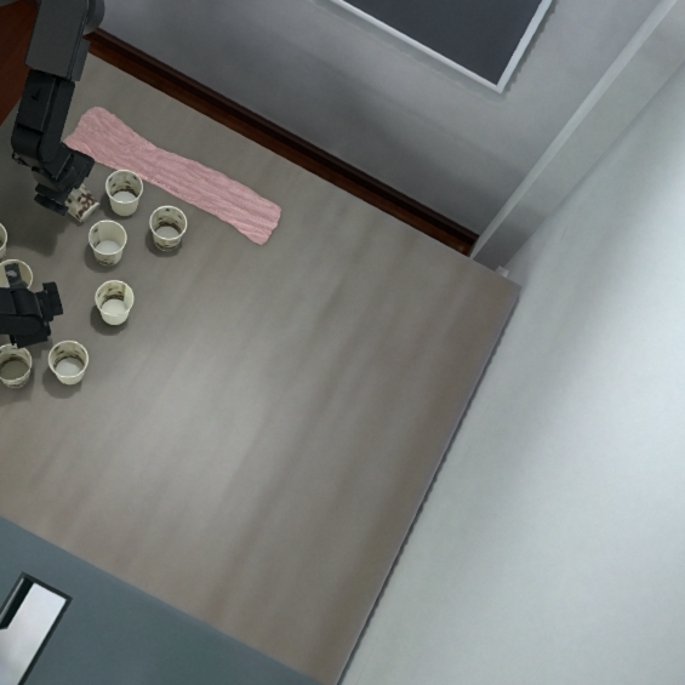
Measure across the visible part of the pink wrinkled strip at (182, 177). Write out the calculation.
Real span: about 49.1 cm
Edges: (78, 123), (275, 226)
Span in pixels = sqrt((275 - 78)^2 + (226 - 123)^2) = 222 px
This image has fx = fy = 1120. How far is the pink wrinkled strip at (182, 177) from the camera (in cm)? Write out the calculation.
Depth = focal length * real span / span in pixels = 1120 * 49.1 / 222 = 247.7 cm
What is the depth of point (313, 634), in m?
2.263
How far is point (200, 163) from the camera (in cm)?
252.7
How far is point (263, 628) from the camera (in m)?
2.248
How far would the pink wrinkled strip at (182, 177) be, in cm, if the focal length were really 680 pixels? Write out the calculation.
Depth = focal length * real span / span in pixels = 680 * 49.1 / 222 = 150.4 cm
